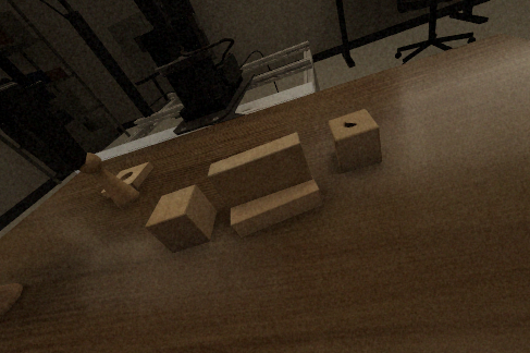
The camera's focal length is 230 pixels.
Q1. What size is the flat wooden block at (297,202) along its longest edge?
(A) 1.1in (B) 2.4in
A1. B

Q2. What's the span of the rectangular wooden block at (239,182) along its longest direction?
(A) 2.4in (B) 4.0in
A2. A

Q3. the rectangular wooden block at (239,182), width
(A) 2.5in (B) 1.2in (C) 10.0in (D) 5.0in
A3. B

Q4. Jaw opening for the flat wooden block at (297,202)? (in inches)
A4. 0.8in

